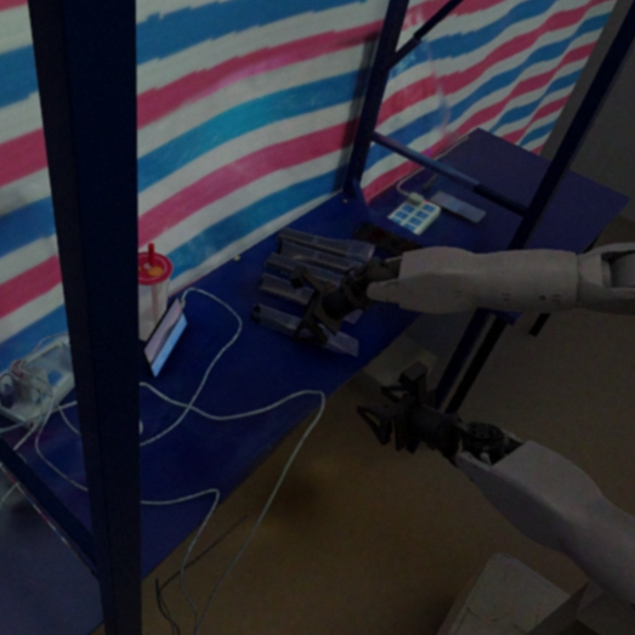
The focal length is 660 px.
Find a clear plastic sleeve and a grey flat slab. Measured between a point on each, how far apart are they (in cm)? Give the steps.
Clear plastic sleeve: pixel (285, 321), depth: about 135.7 cm
Grey flat slab: pixel (472, 215), depth: about 191.1 cm
Offset in the image plane: about 66.9 cm
Depth offset = 191.1 - 135.7 = 55.4 cm
Distance = sqrt(offset in the image plane^2 + depth offset^2) = sqrt(66.9^2 + 55.4^2) = 86.9 cm
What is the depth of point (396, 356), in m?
2.256
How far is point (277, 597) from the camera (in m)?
1.726
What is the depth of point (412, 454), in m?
2.075
